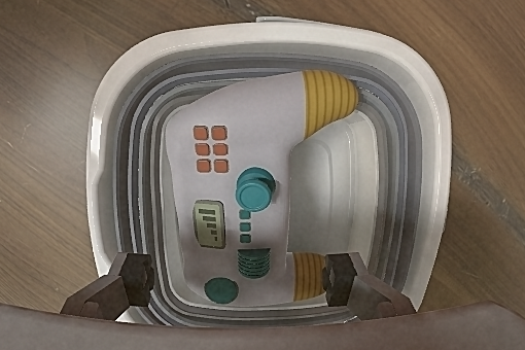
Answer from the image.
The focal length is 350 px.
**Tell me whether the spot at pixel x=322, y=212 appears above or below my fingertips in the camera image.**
The spot at pixel x=322, y=212 appears above the fingertips in the camera image.

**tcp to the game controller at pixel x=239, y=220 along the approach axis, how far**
It's 4.1 centimeters.

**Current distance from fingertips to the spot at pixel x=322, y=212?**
It measures 12.1 centimeters.

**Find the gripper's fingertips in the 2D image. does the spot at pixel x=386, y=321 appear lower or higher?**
In the 2D image, the spot at pixel x=386, y=321 appears lower than the gripper's fingertips.

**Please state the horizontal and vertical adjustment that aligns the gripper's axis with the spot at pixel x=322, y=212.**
It's 6.3 centimeters right and 3.4 centimeters down in the gripper's frame.

